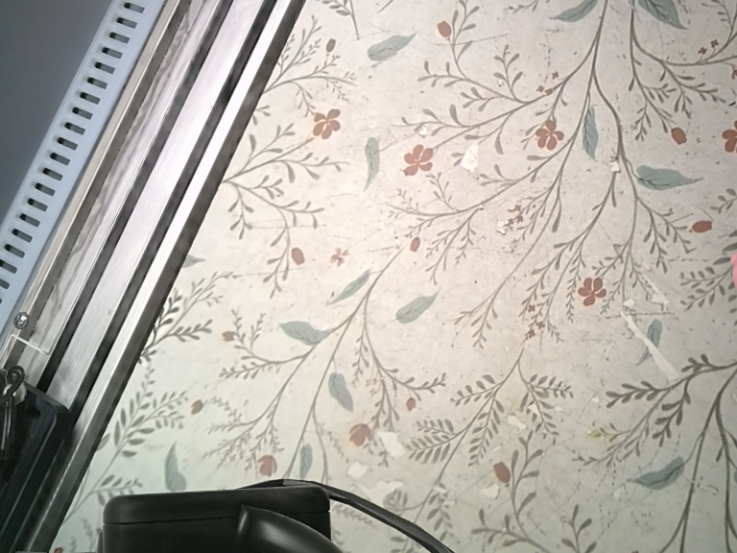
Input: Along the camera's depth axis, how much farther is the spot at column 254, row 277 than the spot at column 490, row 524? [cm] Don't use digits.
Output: eight centimetres
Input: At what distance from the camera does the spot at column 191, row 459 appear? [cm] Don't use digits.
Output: fifty-six centimetres
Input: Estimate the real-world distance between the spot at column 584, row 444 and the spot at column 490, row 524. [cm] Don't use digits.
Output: six centimetres
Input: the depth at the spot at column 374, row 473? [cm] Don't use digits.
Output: fifty-one centimetres
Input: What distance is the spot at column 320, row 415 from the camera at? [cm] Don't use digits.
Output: fifty-three centimetres
